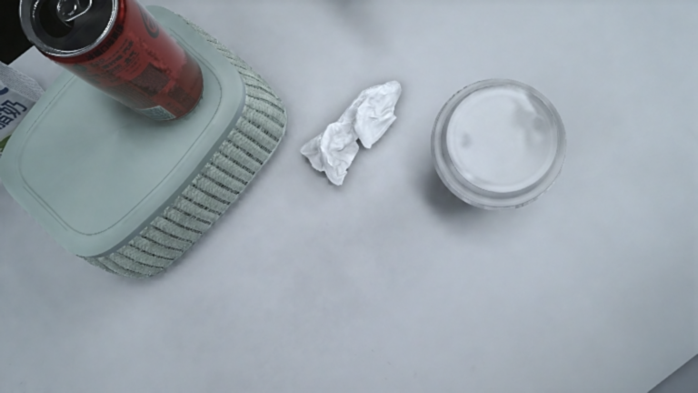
the green basket at pixel [104, 190] depth estimate:
48.7 cm
distance from camera to the red drink can at pixel [165, 74]:
41.6 cm
range delta the crumpled white tissue at pixel [343, 136] minus point [161, 196]:
8.2 cm
lens-to-white cup at pixel [514, 160] distance:
43.6 cm
point [44, 304] camera distance:
58.9 cm
point [184, 217] z-depth:
51.3 cm
distance camera to point [587, 102]:
56.5 cm
viewer distance to point [612, 351]:
53.9 cm
